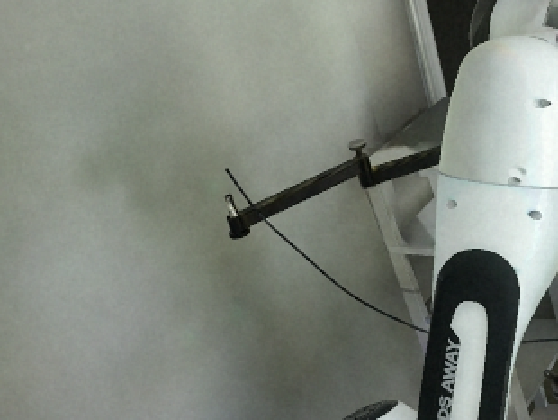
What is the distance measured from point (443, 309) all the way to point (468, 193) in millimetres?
88

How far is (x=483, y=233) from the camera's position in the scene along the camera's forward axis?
0.601m

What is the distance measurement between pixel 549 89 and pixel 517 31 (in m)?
0.089

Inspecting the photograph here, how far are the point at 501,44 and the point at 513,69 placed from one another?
28 mm

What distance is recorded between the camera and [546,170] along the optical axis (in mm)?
594

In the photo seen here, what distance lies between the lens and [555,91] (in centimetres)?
59.3

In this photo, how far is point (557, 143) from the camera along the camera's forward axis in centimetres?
59.5

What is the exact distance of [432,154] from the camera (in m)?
1.322

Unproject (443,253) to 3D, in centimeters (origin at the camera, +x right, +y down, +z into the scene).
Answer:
(12.2, 3.2, 61.5)

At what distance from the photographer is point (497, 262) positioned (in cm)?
58.4

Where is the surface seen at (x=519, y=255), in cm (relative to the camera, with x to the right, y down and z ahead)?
(17.2, 3.3, 59.0)

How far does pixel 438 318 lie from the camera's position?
1.945 ft

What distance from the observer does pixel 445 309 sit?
1.934ft

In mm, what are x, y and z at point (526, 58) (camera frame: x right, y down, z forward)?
(181, -110, 593)

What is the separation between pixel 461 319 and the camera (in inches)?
23.04
